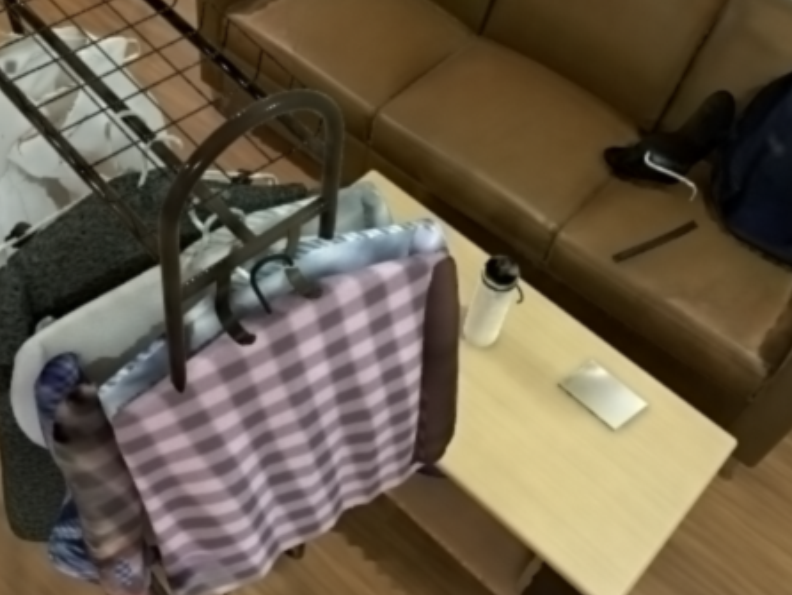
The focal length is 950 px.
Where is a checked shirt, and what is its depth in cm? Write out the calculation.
Pixel: (265, 464)
Edge pixels: (81, 539), (458, 287)
Apparent size = √((458 - 81)² + (539 - 287)²) = 453 px
Physical size ≈ 61.0 cm
Depth = focal length · physical size / apparent size = 950 · 61.0 / 453 = 127.9 cm
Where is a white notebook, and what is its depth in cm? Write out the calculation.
Pixel: (594, 377)
Edge pixels: (574, 373), (630, 417)
Apparent size = √((630 - 574)² + (417 - 373)²) = 71 px
Physical size ≈ 14.5 cm
Depth = focal length · physical size / apparent size = 950 · 14.5 / 71 = 194.0 cm
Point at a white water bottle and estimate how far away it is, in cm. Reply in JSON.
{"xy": [496, 277], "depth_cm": 192.2}
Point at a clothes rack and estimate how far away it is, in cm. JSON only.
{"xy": [332, 167], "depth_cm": 100.0}
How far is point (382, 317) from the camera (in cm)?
121.7
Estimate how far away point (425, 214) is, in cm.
233.4
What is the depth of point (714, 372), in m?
2.236
